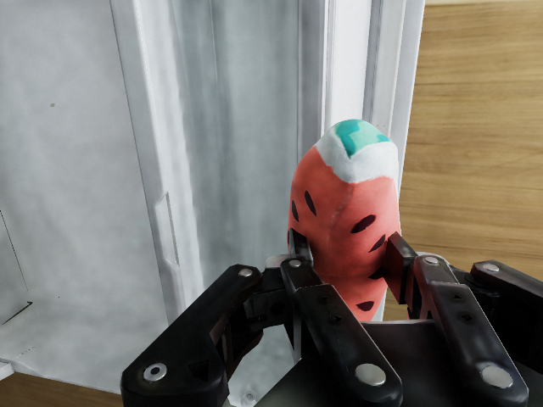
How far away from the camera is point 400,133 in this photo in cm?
28.8

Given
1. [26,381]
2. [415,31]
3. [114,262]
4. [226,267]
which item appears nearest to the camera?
[415,31]

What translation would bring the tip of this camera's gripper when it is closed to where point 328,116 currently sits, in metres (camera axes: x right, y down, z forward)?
(0.001, -0.072, 0.034)

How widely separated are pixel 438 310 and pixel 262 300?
56mm

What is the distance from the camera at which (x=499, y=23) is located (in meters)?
0.354

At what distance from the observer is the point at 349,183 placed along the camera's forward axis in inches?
4.51

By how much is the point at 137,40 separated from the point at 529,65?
15.49 inches

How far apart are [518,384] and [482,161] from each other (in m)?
0.402

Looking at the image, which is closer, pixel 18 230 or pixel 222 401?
pixel 222 401

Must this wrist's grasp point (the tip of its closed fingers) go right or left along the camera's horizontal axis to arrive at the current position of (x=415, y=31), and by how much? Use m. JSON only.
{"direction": "right", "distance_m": 0.076}

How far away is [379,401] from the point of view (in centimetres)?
6.6

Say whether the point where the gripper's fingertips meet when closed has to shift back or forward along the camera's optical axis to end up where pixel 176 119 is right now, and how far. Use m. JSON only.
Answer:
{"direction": "forward", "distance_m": 0.066}

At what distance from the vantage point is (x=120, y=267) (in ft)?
1.368

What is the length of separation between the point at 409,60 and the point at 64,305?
51.3cm

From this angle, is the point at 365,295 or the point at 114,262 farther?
the point at 114,262

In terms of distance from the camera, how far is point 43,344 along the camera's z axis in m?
0.427

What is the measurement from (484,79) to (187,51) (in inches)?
12.76

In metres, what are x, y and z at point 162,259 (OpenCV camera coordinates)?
(-0.078, 0.040, 0.243)

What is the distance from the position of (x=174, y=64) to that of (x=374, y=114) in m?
0.155

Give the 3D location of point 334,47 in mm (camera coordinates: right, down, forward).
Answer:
(36, -88, 191)

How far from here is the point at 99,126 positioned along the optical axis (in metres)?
0.346

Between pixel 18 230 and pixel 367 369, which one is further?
pixel 18 230

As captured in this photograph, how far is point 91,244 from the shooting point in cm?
41.4

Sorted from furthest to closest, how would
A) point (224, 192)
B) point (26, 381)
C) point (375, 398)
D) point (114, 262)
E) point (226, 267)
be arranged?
point (26, 381)
point (114, 262)
point (226, 267)
point (224, 192)
point (375, 398)

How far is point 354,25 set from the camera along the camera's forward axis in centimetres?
22.3

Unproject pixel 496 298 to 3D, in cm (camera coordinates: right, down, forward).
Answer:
(7.6, 3.2, 11.5)

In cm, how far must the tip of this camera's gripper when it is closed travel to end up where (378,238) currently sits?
3.1
